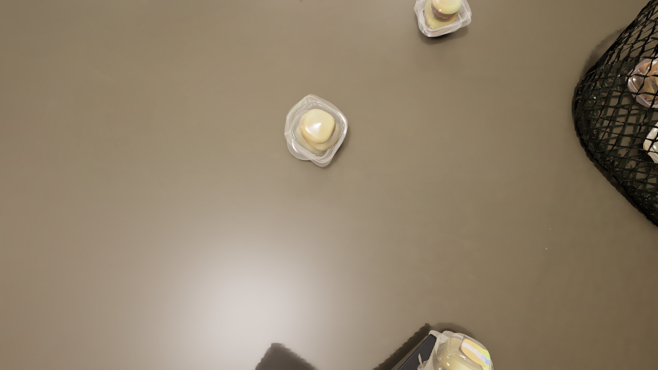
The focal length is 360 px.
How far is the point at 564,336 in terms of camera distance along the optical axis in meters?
0.235

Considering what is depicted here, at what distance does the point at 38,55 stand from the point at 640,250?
47.2 cm

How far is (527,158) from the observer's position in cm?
27.1

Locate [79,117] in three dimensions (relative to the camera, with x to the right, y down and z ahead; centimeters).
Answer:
(-18.6, -5.0, 26.9)

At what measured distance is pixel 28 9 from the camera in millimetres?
295

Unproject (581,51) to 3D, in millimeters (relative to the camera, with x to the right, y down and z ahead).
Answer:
(211, -112, 303)

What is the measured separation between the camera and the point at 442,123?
278mm

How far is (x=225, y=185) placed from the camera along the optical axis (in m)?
0.257

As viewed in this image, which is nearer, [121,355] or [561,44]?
[121,355]

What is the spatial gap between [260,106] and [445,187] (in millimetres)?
151

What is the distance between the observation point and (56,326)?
0.741ft

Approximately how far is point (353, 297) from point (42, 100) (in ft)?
0.891

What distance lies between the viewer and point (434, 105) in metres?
0.282

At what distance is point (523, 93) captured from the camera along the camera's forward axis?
28.8cm

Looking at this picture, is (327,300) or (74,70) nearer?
(327,300)

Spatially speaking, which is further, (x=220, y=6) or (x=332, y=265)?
(x=220, y=6)

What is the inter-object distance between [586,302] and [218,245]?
251 mm
